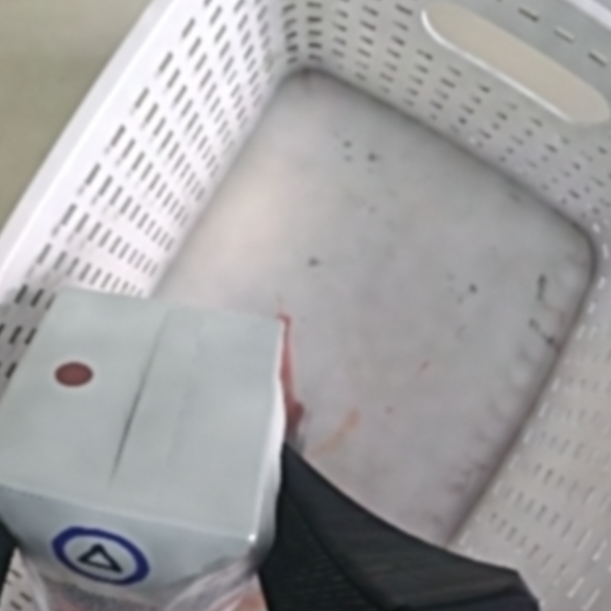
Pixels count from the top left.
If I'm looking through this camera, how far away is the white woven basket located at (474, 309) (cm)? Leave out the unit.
18.5
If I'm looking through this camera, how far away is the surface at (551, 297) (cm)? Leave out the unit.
18.7
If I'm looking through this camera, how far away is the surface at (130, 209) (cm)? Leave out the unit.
13.2
